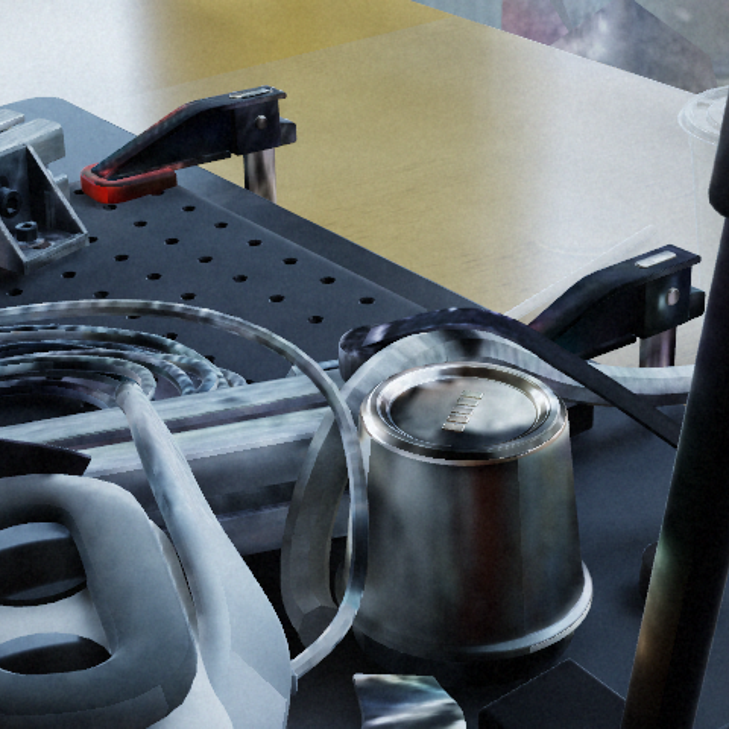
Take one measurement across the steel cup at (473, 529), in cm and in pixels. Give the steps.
Actual size: about 9.3 cm
Edge pixels: (470, 687), (478, 363)
Size in pixels = sqrt((478 - 470)^2 + (687 - 363)^2) = 324 px
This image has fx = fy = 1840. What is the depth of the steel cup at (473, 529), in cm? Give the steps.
Distance = focal length * actual size / size in pixels = 1840 * 9.3 / 324 = 52.8 cm
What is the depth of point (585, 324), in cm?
65.4
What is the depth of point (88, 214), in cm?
81.6
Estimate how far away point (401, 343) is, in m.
0.553
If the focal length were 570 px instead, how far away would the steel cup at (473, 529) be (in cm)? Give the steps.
Distance = focal length * actual size / size in pixels = 570 * 9.3 / 324 = 16.4 cm
